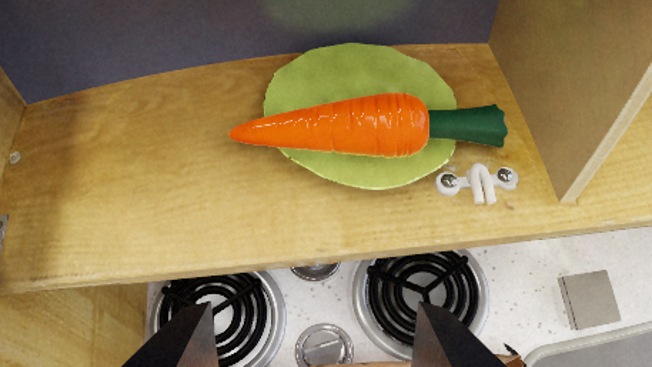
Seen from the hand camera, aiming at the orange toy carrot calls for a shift up.
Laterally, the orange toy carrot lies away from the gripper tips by 1.4 inches right.
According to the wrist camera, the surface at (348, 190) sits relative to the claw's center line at 0.8 inches up.
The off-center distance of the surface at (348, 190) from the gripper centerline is 0.6 inches right.
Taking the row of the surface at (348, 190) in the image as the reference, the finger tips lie below it.
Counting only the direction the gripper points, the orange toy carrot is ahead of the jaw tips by 3.2 inches.
